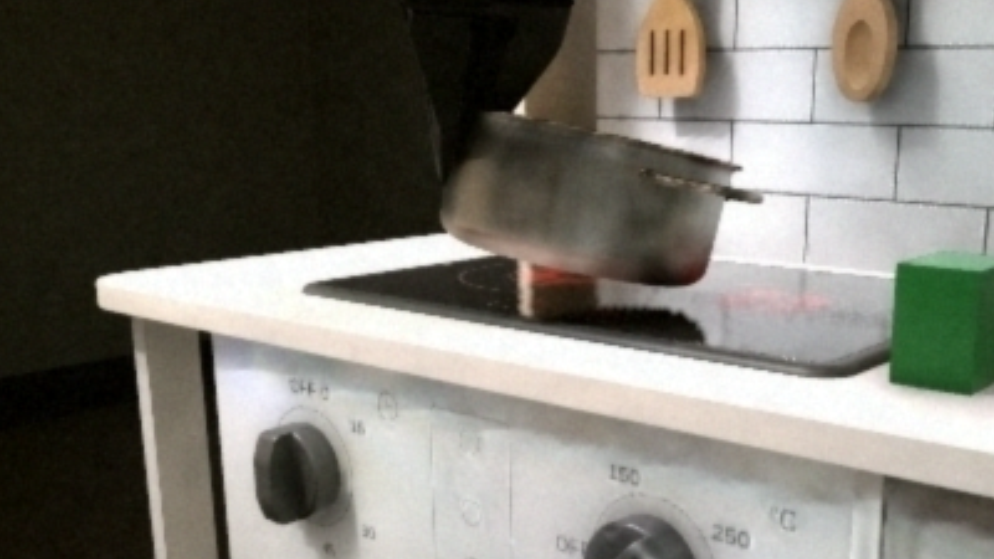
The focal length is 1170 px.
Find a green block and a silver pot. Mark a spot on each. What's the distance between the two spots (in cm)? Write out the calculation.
Green block: pixel (957, 316), depth: about 35.2 cm
Silver pot: pixel (590, 209), depth: about 42.5 cm
Offset across the image: about 12.1 cm
Depth offset = 42.5 - 35.2 = 7.3 cm
Straight-line distance = sqrt(offset across the image^2 + depth offset^2) = sqrt(12.1^2 + 7.3^2) = 14.1 cm
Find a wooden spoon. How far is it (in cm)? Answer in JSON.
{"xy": [866, 58], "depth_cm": 56.9}
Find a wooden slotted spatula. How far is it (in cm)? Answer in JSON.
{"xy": [669, 38], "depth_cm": 63.0}
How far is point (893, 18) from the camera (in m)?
0.554
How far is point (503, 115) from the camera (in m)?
0.426
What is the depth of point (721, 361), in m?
0.398
